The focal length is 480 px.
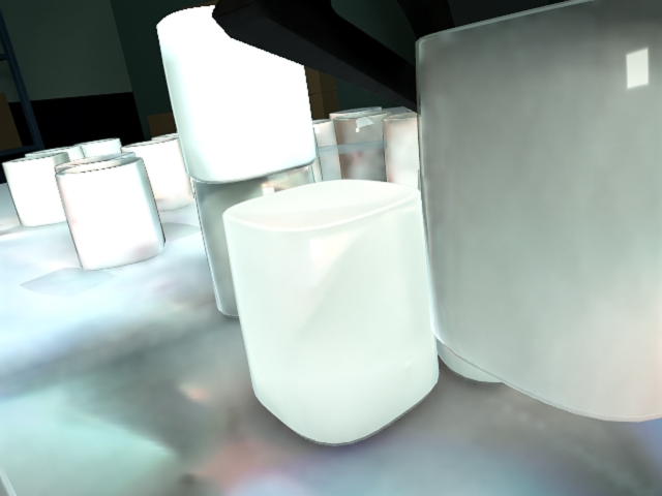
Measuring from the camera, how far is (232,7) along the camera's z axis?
0.348ft

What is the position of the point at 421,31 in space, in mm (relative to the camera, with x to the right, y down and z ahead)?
(26, -63, 141)

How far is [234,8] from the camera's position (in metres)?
0.105

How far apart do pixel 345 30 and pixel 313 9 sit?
0.034 ft

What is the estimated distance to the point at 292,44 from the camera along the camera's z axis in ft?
0.371

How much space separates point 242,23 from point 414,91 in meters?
0.052

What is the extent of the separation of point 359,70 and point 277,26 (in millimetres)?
25

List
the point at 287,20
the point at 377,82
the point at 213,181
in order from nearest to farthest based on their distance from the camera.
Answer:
1. the point at 287,20
2. the point at 377,82
3. the point at 213,181

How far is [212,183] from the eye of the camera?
271 mm

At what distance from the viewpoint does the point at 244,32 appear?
11.1cm

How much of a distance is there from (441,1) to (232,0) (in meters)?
0.064

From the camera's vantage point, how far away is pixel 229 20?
0.355ft

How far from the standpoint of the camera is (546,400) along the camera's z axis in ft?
0.382

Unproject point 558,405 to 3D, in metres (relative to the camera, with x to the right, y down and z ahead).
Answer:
(0.054, 0.038, 0.115)

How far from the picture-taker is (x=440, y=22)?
0.139 meters

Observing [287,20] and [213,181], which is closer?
[287,20]

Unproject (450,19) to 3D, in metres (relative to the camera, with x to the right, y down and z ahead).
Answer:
(0.035, -0.068, 0.142)

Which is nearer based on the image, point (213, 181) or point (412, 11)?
point (412, 11)

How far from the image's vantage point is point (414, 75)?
134 millimetres

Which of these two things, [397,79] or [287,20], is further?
[397,79]

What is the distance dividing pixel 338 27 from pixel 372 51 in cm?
1.2

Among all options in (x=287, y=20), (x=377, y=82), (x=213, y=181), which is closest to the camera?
(x=287, y=20)
